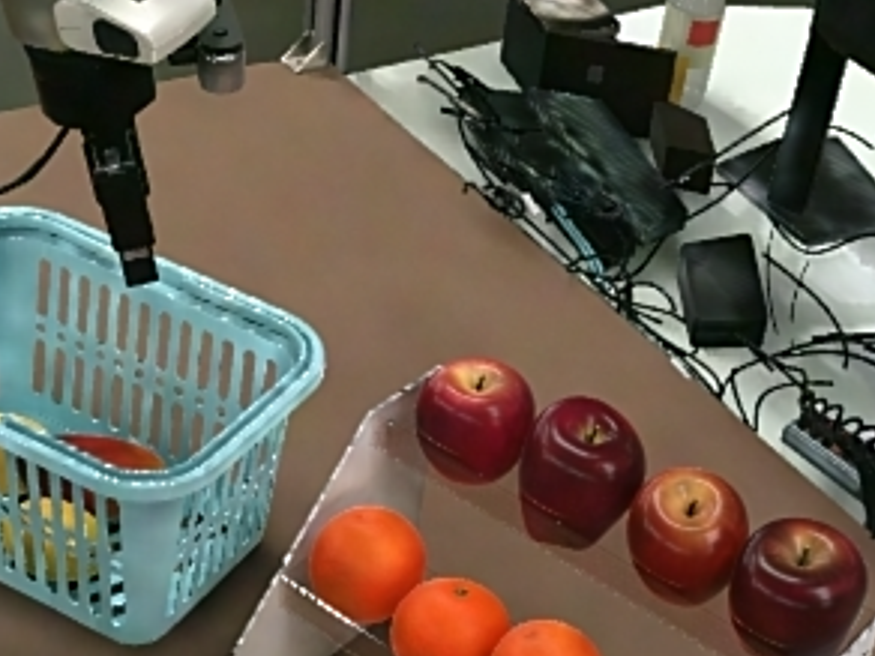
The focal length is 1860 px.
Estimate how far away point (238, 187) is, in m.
1.869
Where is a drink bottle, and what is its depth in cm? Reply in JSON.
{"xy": [690, 16], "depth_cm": 205.8}
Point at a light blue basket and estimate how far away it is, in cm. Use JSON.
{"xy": [10, 292], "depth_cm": 147.1}
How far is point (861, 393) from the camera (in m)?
1.715
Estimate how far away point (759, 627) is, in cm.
108.3
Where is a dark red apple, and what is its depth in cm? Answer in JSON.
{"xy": [582, 450], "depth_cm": 114.9}
